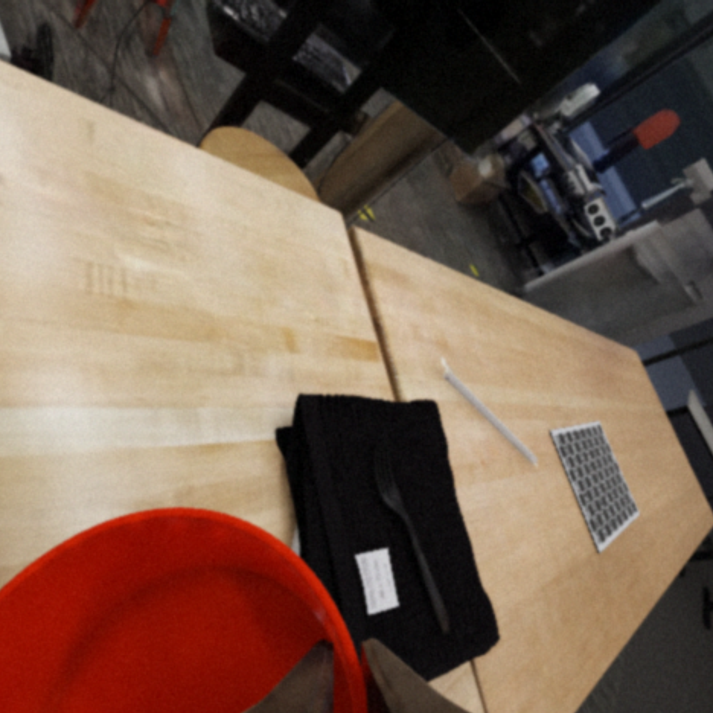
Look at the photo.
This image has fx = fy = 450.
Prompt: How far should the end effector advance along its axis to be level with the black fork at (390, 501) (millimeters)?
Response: 249

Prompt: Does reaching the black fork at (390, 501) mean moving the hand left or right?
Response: right

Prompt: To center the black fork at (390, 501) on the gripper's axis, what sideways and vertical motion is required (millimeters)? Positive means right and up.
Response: [42, -149]

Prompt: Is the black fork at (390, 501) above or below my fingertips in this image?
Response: above

